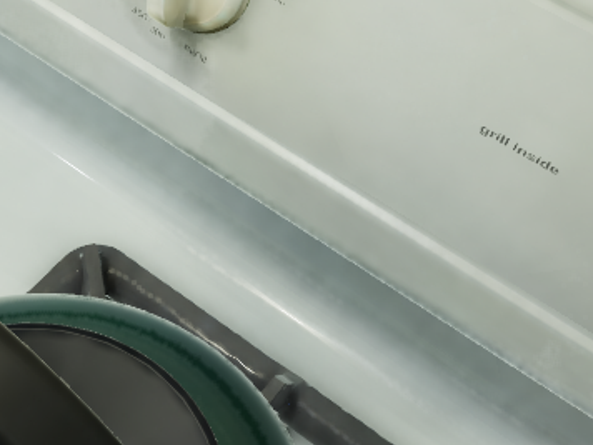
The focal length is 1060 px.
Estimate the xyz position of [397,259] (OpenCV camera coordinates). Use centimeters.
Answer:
(3.8, 1.4, 40.2)

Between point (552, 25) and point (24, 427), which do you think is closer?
point (24, 427)

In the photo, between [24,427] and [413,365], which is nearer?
[24,427]

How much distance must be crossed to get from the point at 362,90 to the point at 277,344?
0.188 meters

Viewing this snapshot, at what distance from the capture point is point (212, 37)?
0.404 m

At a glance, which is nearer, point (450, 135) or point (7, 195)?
point (450, 135)

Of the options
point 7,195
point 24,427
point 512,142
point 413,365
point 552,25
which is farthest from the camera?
point 7,195

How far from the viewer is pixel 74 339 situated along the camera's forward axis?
373mm

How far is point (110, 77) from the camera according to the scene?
0.439m

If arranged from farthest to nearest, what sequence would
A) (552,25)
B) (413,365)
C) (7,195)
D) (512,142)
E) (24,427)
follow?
(7,195)
(413,365)
(512,142)
(552,25)
(24,427)

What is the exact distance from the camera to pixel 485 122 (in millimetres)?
359

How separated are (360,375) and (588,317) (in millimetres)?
173

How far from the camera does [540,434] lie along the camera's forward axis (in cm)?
49.8

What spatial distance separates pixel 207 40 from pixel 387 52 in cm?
7.7

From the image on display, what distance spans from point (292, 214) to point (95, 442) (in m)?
0.182

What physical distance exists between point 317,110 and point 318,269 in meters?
0.148

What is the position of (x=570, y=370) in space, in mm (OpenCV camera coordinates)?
(98, 53, 383)

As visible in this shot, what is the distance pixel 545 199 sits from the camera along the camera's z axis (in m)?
0.360

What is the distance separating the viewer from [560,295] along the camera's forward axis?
1.225 ft

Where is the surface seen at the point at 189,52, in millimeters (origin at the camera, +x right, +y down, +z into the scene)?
(-42, -67, 413)

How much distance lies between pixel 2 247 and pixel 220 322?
12.3 cm

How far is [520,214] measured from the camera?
0.367 meters

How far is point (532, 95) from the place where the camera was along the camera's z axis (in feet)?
1.135
